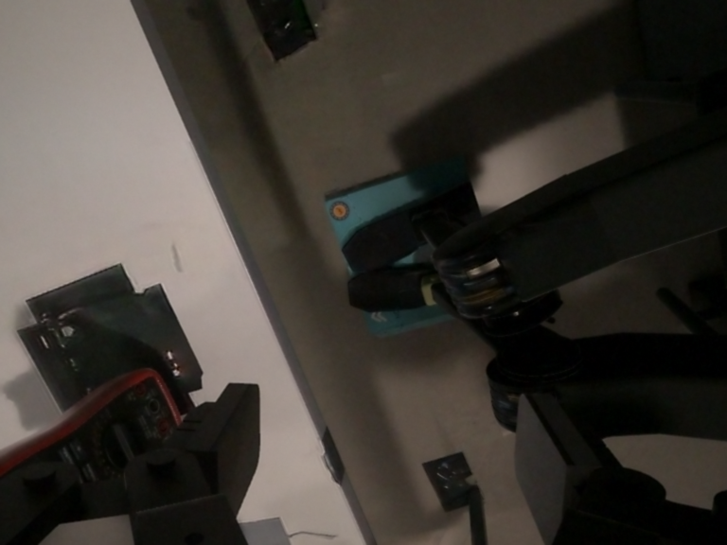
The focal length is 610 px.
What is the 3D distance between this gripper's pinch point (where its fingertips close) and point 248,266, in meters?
0.351

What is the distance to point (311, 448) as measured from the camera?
52.2 centimetres

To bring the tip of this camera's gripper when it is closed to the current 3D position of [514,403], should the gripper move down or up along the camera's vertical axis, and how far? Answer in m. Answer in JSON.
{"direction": "down", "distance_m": 0.108}

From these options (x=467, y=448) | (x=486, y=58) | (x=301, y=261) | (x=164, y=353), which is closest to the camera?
(x=164, y=353)

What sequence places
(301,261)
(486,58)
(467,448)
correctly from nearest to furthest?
(486,58)
(301,261)
(467,448)

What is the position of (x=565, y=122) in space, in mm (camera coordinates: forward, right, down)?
(1058, 351, -261)

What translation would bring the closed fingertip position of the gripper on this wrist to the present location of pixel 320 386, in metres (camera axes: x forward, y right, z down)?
(1.117, -0.096, 0.199)

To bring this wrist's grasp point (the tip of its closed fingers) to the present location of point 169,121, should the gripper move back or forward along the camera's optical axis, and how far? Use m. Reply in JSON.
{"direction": "forward", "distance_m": 0.302}

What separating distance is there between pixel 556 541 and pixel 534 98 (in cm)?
106.4

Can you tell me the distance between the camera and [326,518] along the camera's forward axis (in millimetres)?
542

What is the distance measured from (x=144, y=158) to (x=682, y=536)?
443 millimetres

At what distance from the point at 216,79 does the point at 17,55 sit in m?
0.681

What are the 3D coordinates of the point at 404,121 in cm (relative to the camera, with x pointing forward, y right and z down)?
(108.8, 7.4, -27.0)

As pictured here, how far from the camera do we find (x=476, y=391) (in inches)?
48.40

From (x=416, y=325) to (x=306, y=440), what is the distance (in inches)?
26.49

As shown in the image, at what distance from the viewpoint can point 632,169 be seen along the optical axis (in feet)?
1.899

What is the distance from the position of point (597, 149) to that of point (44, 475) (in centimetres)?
110.0

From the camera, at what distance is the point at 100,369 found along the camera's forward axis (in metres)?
0.521

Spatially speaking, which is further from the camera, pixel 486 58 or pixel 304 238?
pixel 304 238

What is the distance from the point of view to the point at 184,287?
0.490 metres

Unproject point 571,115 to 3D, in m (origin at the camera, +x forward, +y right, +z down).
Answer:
(1.054, 0.360, -0.271)

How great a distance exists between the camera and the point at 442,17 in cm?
103.0

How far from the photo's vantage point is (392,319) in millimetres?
1160

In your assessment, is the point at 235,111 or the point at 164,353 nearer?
the point at 164,353

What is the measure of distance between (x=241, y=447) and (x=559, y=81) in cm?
104.2

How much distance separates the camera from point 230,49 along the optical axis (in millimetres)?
1084
